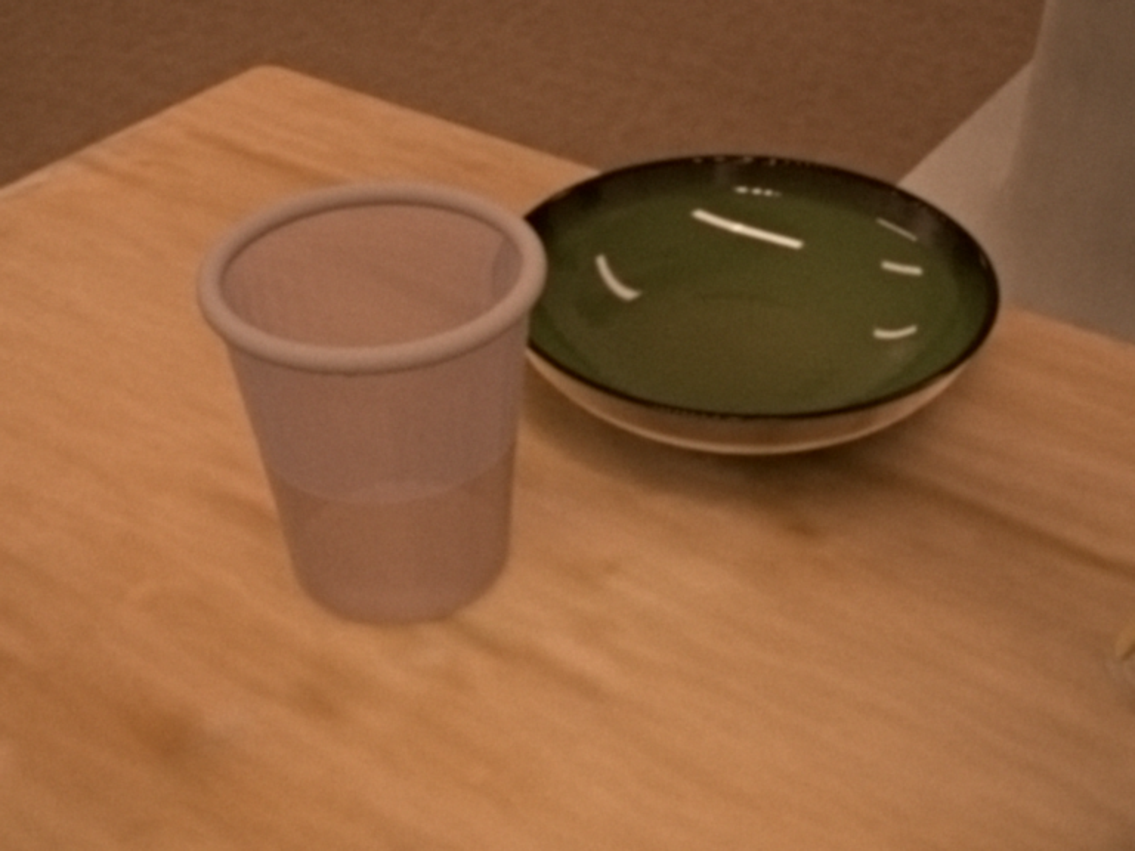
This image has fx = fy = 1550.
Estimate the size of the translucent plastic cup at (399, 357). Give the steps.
True span ≈ 14.4 cm
Edges: (338, 186), (484, 593)
Span in pixels = √((484 - 338)² + (593 - 186)²) = 432 px
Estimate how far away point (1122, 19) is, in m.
0.846
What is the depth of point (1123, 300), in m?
0.932
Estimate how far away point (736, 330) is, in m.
0.647
